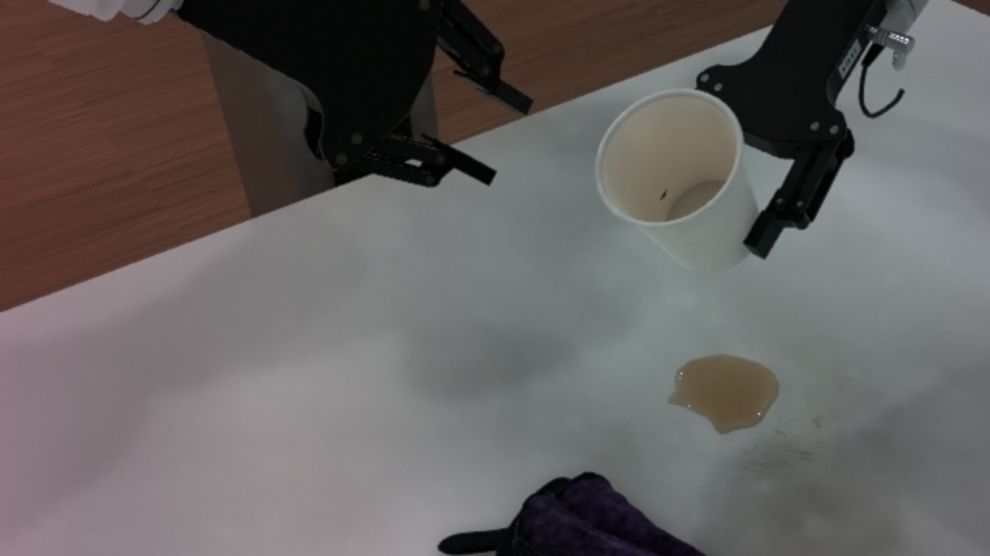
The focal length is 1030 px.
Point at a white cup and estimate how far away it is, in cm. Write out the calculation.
Location: (697, 140)
Edges: (654, 93), (693, 271)
Apparent size = sqrt((693 - 654)^2 + (271 - 93)^2) = 182 px
Physical size: about 9.5 cm
Depth = focal length * physical size / apparent size = 1030 * 9.5 / 182 = 53.8 cm
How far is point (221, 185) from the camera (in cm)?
220.3
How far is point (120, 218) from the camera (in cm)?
211.5
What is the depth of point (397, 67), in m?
0.417
